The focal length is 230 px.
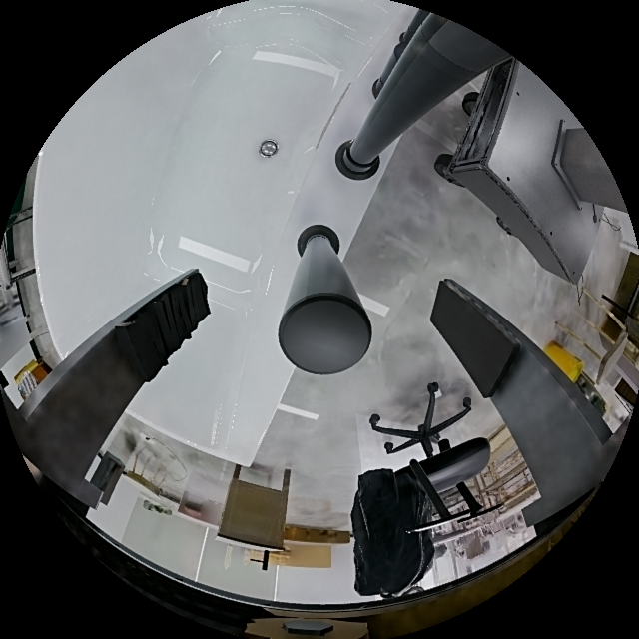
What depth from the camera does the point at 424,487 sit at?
66.2cm

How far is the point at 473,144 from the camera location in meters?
0.342

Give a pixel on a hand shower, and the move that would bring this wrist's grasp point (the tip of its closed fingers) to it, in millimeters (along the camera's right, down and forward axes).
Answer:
(338,332), offset (5, 14, -22)

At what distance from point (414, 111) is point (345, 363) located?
0.340 ft

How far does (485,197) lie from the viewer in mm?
400

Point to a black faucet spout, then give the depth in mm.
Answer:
(414,96), 47 mm

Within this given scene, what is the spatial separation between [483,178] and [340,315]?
0.523 meters

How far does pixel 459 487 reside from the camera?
2.807 feet

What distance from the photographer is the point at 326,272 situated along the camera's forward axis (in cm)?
8.0

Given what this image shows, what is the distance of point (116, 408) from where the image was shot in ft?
0.123

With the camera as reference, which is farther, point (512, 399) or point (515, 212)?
point (515, 212)

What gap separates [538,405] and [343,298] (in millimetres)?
58

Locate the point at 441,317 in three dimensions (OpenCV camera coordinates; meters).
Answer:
(0.048, -0.001, 0.080)

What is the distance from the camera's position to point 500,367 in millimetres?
45

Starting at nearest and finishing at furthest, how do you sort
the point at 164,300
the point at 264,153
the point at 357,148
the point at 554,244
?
the point at 164,300 → the point at 357,148 → the point at 554,244 → the point at 264,153

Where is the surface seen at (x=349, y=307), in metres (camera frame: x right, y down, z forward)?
(0.008, -0.003, 0.061)

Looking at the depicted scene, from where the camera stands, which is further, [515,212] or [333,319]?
[515,212]

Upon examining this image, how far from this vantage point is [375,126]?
8.7 centimetres

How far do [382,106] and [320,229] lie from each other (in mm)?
156
